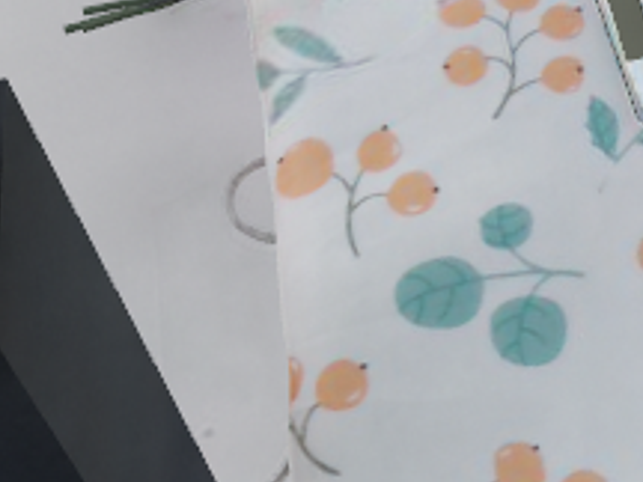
What's the camera's distance to the spot at (87, 429)?
86cm
What's the depth of the spot at (34, 394) in this frame?
78cm
If I'm looking through this camera, how far away is the spot at (13, 415)?
79cm
The spot at (43, 185) — depth?
85cm
Tell me the distance from the viewpoint to the spot at (43, 200).
85cm
